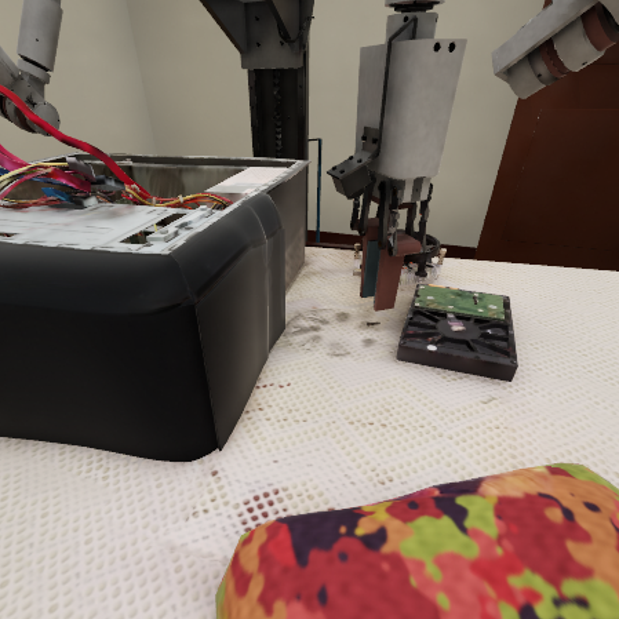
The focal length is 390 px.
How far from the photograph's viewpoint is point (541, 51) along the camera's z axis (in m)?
0.53

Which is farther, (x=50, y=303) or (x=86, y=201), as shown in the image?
(x=86, y=201)

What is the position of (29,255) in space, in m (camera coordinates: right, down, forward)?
(-0.167, -0.029, 0.232)

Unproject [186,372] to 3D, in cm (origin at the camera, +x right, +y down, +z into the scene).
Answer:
(-7.3, 4.0, 22.4)

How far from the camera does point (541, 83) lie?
558mm

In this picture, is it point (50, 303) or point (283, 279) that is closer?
point (50, 303)

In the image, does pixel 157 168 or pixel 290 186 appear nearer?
pixel 290 186

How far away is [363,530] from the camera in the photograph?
15.3cm

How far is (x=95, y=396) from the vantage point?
0.23 m

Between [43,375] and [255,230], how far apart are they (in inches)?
6.91

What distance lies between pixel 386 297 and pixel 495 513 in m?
0.25

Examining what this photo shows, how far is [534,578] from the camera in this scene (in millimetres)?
140

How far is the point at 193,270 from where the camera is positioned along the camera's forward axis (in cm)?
22.1

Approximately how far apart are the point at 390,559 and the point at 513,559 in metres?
0.05

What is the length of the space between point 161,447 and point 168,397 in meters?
0.05

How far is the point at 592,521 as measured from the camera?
0.518ft

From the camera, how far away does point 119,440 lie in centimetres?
25.1
